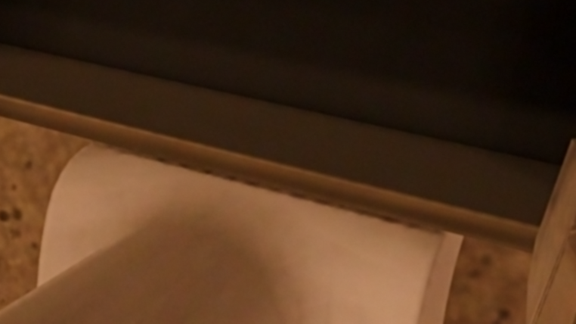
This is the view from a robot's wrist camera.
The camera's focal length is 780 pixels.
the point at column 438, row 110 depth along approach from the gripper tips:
31.6 cm
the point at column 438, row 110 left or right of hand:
right
